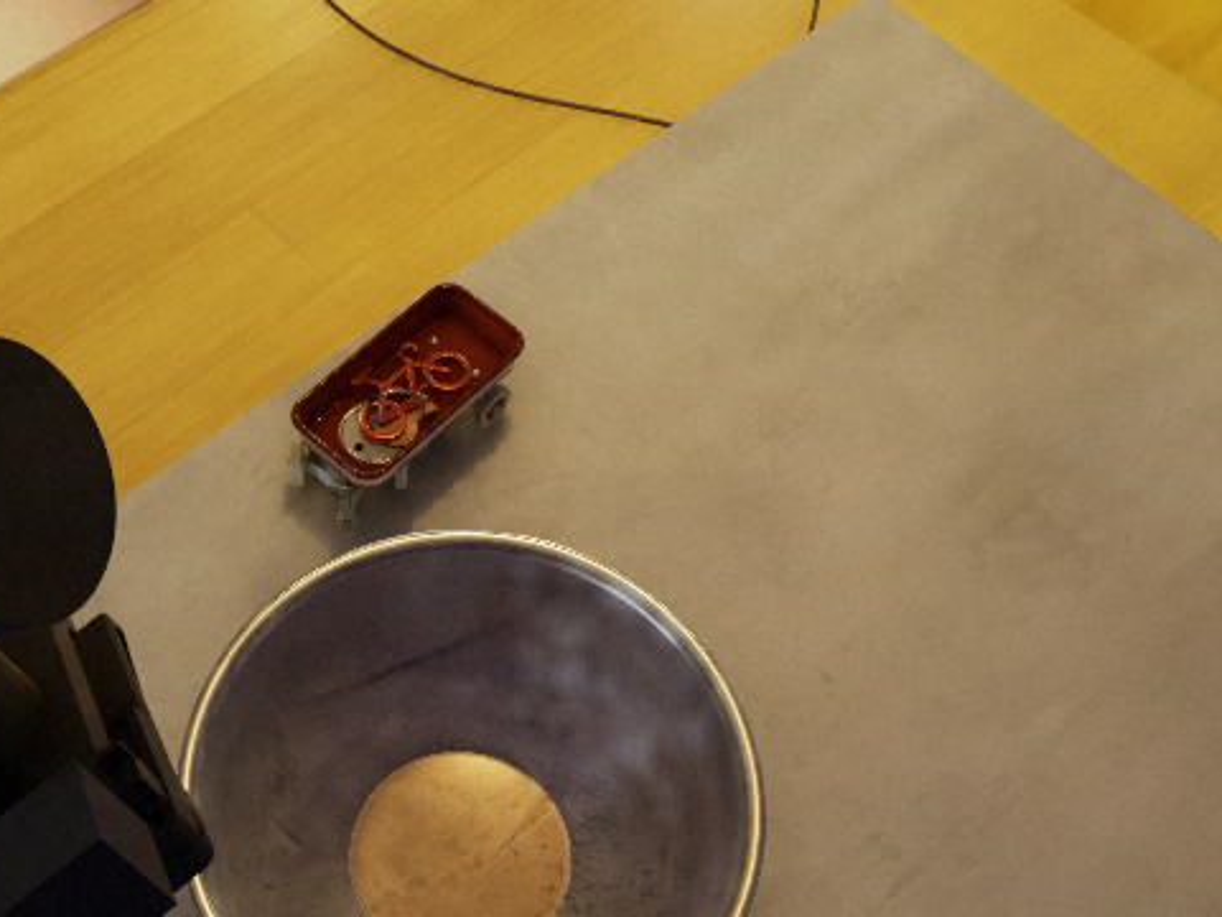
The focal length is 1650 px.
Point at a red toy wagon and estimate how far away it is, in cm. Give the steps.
Position in the image: (484, 327)
Opposite edges: (317, 475), (506, 318)
Span in the image = √((506 − 317)² + (475 − 318)²) = 246 px
Real span ≈ 10.5 cm
Depth = focal length × real span / span in the image = 1650 × 10.5 / 246 = 70.4 cm
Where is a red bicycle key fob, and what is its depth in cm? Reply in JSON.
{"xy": [418, 401], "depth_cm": 68.7}
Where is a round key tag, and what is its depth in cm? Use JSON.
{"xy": [372, 457], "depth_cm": 68.2}
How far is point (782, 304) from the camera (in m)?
0.76
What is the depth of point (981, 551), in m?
0.70
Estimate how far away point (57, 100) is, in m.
1.85
